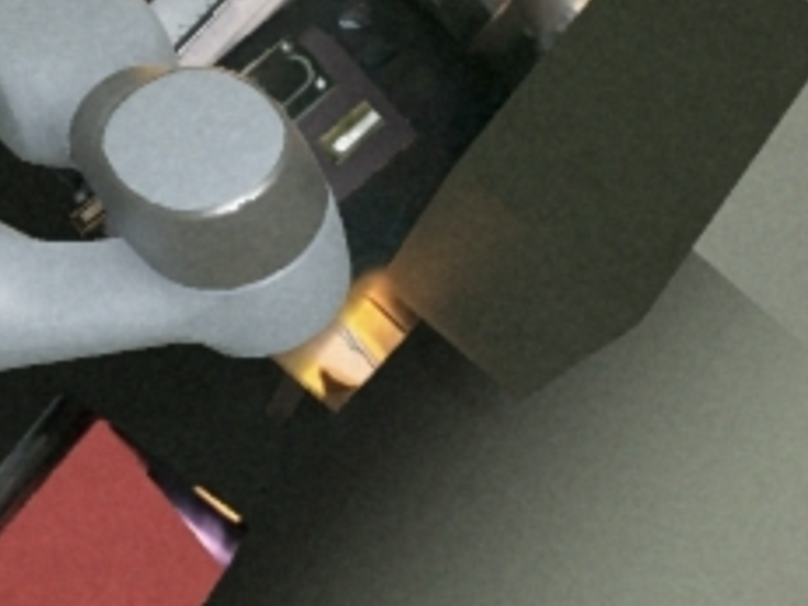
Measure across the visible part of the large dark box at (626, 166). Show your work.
Real span ≈ 17.1 cm
Edges: (521, 81), (705, 231)
Span in pixels = √((705 - 521)² + (231 - 81)²) = 237 px
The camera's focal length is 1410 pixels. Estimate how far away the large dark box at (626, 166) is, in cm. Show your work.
Depth = focal length · real span / span in pixels = 1410 · 17.1 / 237 = 101.7 cm
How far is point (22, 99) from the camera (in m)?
0.726
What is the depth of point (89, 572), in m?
1.372
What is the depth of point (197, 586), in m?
1.392
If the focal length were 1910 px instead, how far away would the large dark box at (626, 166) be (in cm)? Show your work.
Depth = focal length · real span / span in pixels = 1910 · 17.1 / 237 = 137.8 cm
